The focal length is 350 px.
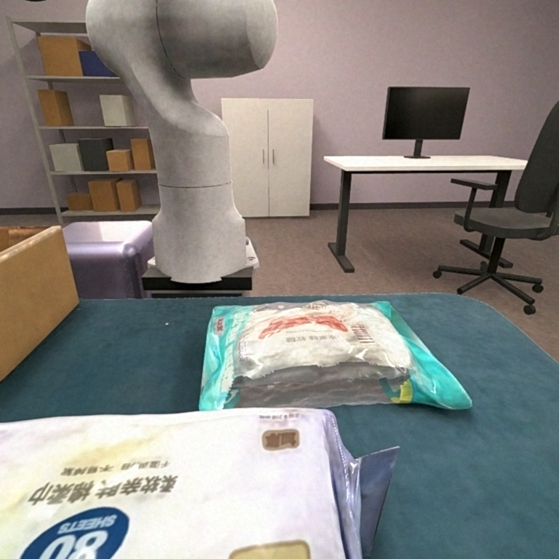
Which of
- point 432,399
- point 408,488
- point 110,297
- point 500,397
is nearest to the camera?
point 408,488

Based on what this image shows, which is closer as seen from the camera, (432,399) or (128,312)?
(432,399)

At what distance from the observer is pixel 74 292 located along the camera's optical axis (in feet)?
1.599

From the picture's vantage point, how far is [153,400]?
1.066 feet

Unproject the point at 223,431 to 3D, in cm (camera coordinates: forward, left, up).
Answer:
(17.6, 2.8, -7.7)

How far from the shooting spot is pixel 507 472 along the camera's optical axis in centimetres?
25.9

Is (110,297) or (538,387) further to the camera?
(110,297)

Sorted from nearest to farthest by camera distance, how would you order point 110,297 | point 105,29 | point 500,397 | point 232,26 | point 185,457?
point 185,457
point 500,397
point 232,26
point 105,29
point 110,297

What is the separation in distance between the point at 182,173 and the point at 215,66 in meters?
0.139

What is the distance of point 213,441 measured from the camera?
0.172m

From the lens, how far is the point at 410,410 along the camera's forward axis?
315 millimetres

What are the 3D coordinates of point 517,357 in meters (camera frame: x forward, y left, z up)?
(0.386, -0.264, -0.087)

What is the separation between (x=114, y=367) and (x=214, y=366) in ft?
0.415

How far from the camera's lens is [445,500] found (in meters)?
0.239

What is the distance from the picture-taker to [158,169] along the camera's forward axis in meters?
0.496

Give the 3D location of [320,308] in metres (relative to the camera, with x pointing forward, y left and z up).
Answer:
(0.366, -0.043, -0.031)

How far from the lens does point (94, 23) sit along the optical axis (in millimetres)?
434

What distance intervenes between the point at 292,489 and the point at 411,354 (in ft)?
0.724

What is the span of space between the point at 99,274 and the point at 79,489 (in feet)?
1.900

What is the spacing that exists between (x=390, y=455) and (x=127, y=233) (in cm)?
68.3

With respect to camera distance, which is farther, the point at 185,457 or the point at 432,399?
the point at 432,399

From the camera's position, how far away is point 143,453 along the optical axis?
167 millimetres

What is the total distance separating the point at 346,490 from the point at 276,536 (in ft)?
0.118
